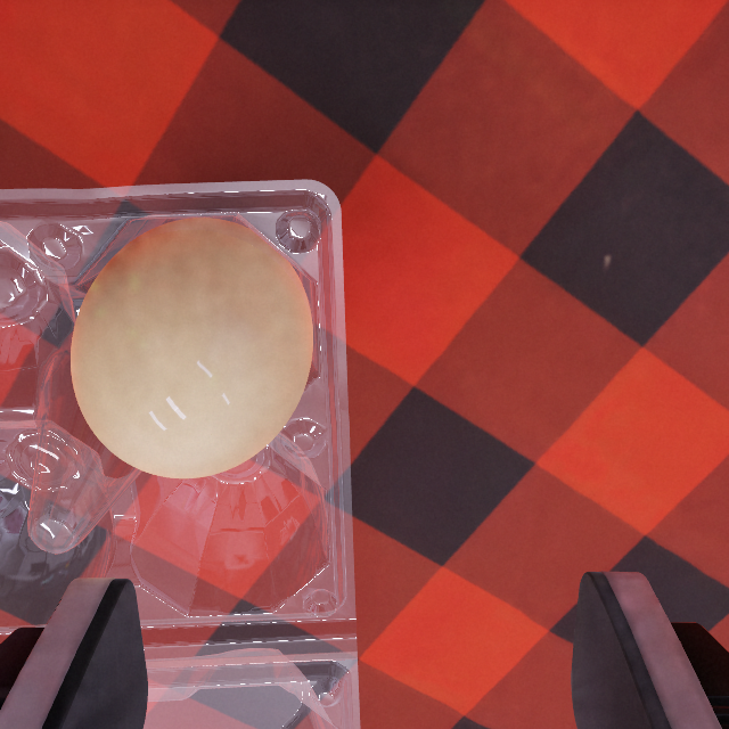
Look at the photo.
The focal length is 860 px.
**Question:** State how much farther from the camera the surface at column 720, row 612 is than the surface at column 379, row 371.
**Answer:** 39 millimeters.

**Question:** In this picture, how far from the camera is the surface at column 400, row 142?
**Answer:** 187 millimeters.

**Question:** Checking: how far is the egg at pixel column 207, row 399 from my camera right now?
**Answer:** 139 millimeters.

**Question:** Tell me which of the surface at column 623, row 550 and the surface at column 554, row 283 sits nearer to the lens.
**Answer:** The surface at column 554, row 283.

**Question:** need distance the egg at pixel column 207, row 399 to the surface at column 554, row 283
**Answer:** 98 millimeters.

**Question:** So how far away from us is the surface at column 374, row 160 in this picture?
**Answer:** 189 millimeters.

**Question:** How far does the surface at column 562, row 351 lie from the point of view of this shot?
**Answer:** 211 millimeters.

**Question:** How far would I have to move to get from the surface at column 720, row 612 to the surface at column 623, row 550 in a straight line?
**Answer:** 39 millimeters.

